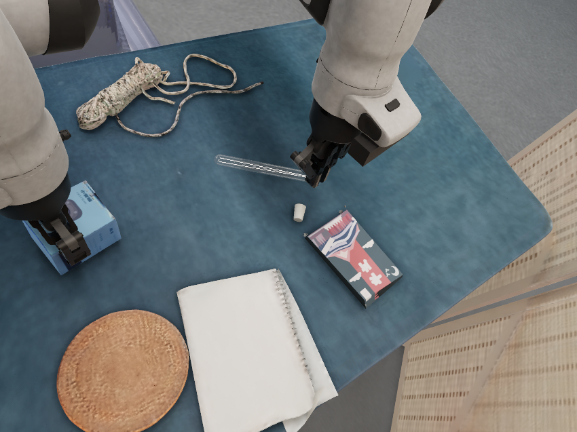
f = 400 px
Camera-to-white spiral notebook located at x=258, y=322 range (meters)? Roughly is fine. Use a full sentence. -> From where the picture was taken, the white spiral notebook located at x=258, y=322 is about 0.58 m away.
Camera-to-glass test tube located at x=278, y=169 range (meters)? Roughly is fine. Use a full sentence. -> From where the picture was taken, the glass test tube located at x=278, y=169 is about 0.71 m away.
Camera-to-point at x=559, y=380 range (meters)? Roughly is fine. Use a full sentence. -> From where the picture was taken, the point at x=559, y=380 is about 0.76 m away.
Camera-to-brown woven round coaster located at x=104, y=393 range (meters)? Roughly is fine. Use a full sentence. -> From where the picture was taken, the brown woven round coaster located at x=104, y=393 is about 0.51 m away.
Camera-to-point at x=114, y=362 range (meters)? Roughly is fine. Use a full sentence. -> From where the picture was taken, the point at x=114, y=362 is about 0.52 m away.
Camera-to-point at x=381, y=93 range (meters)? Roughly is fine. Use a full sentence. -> From where the picture was taken, the point at x=381, y=93 is about 0.42 m away.
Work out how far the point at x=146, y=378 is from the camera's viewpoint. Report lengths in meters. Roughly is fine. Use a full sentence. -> The distance between the lens and the point at x=146, y=378 is 0.52 m.
